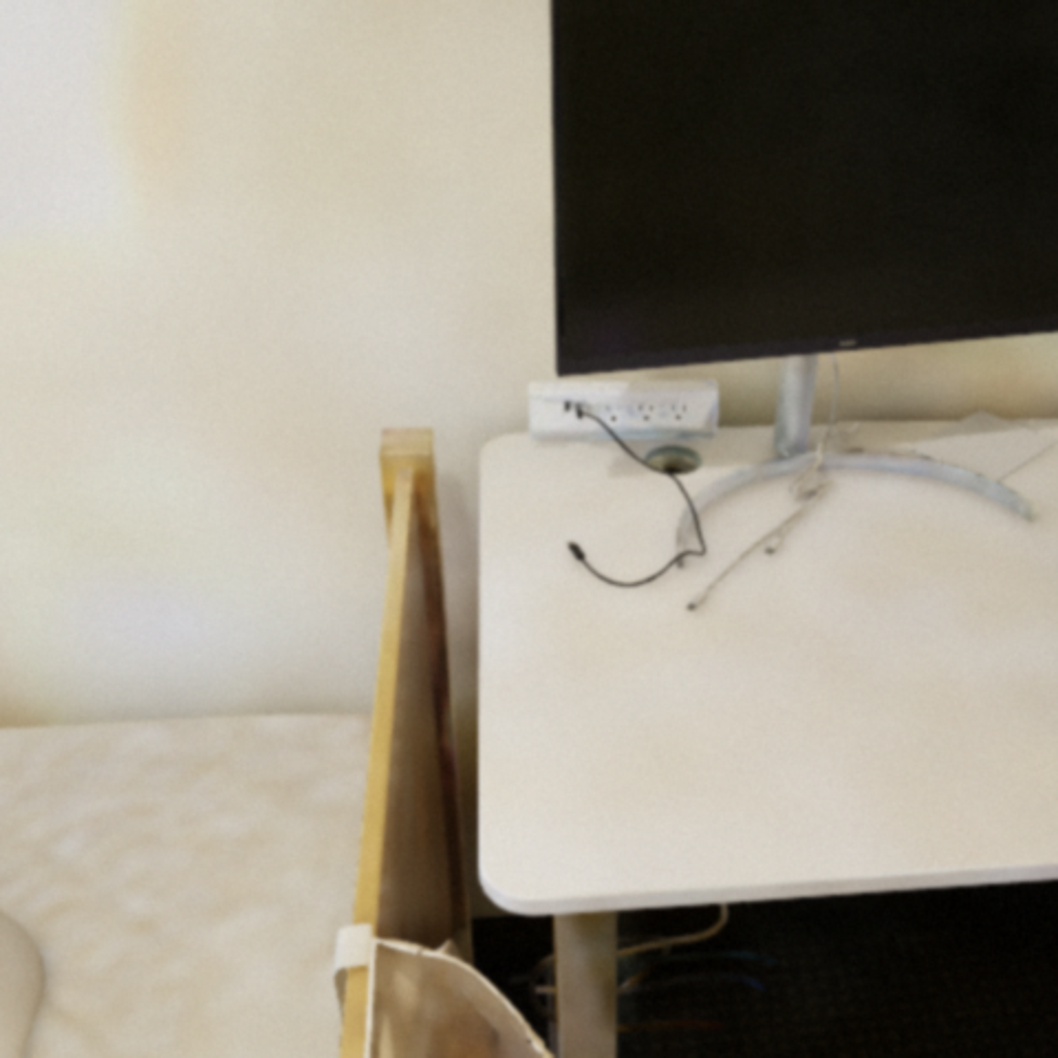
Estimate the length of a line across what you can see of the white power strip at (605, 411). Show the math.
Real size ≈ 22.1 cm
Endpoints: (529, 412), (718, 410)
Size in the image = √((718 - 529)² + (412 - 410)²) = 189 px
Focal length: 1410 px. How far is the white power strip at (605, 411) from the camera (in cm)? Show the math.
Distance from the camera = focal length · real size / size in the image = 1410 · 22.1 / 189 = 164.9 cm
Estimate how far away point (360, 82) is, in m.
1.47
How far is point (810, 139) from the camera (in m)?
1.34
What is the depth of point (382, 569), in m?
1.80
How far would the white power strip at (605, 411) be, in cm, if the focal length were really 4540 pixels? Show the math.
Distance from the camera = focal length · real size / size in the image = 4540 · 22.1 / 189 = 530.9 cm
